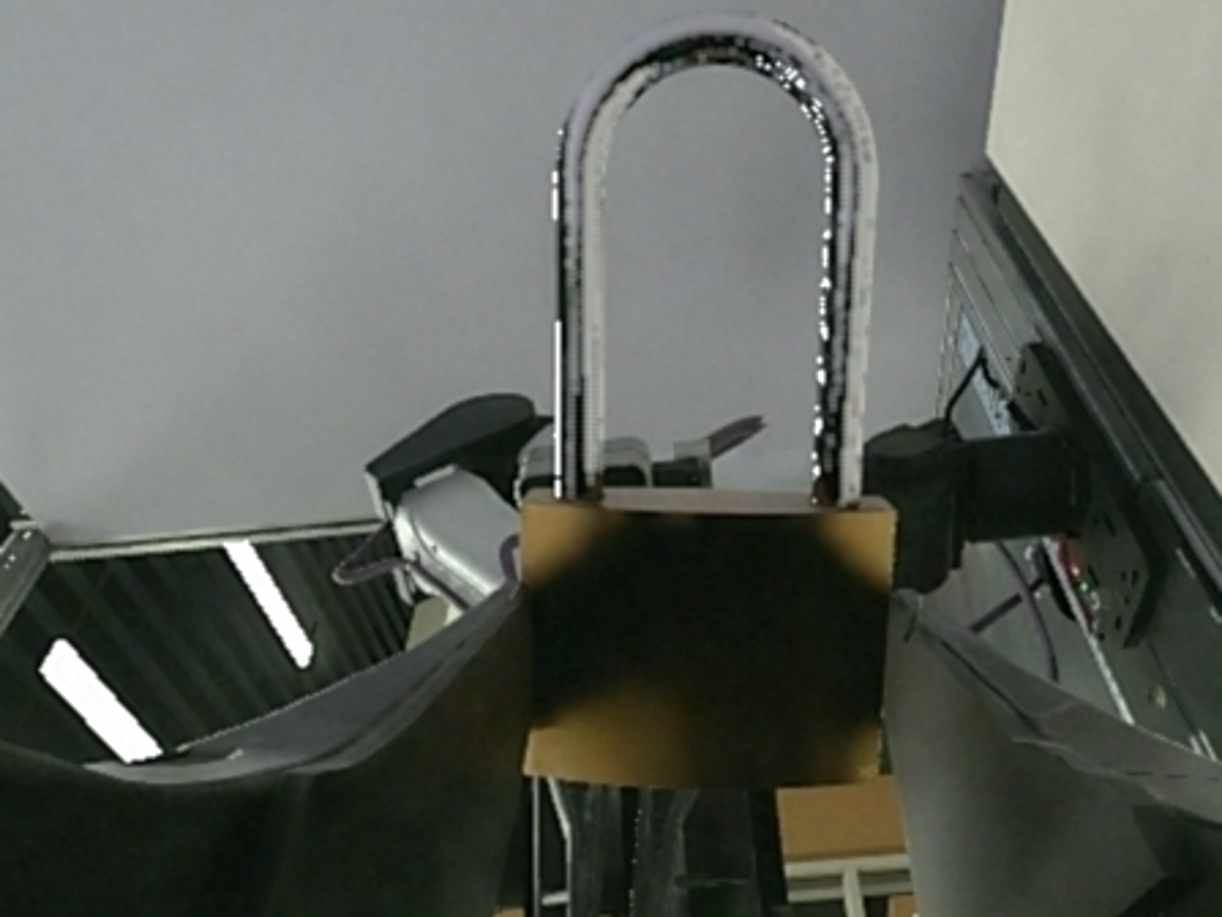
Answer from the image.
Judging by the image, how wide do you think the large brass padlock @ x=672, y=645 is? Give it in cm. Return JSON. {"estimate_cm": 4.6}
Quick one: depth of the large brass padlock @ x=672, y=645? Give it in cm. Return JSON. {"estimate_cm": 13.9}
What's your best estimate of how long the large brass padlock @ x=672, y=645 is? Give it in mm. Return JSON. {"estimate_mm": 114}
